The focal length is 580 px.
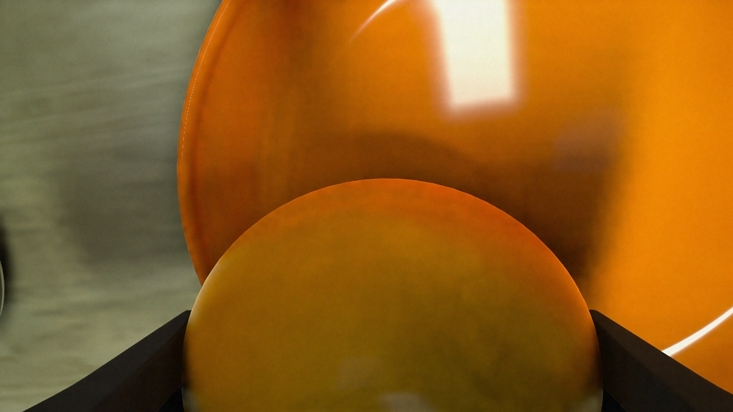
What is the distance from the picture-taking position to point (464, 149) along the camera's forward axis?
0.12 meters

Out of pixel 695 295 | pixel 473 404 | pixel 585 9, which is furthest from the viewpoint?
pixel 695 295

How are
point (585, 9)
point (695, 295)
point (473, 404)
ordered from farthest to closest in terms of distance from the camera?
point (695, 295) → point (585, 9) → point (473, 404)

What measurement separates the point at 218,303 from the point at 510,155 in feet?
0.22

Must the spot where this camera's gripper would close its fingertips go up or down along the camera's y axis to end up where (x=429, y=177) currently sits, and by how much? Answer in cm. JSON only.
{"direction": "up", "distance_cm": 3.2}

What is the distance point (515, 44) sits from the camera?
0.11m

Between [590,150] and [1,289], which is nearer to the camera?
[590,150]

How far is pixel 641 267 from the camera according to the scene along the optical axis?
136mm

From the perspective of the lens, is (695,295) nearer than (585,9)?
No

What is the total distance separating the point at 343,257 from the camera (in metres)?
0.09

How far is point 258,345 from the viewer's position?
84mm

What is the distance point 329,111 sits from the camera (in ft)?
0.39

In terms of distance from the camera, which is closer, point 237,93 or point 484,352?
point 484,352

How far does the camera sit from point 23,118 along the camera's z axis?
127mm

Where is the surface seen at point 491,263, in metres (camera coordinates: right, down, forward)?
(0.019, 0.009, 0.087)

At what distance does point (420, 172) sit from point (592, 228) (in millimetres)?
42

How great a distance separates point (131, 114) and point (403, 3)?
6.3 centimetres

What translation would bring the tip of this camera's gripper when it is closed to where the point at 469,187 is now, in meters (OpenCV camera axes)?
(0.018, -0.029, 0.011)

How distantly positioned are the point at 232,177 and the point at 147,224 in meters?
0.03

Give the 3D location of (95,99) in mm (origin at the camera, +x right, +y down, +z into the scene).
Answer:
(-58, -23, 125)

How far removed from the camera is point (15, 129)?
129 mm

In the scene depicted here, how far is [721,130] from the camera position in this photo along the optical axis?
0.390 feet

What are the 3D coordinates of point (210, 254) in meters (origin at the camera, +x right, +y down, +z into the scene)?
(-0.033, 0.010, 0.125)

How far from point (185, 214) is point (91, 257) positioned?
0.04m

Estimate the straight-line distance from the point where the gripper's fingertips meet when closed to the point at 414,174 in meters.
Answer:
0.03

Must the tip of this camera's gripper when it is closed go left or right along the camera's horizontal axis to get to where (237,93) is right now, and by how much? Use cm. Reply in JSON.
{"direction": "left", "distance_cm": 2.9}
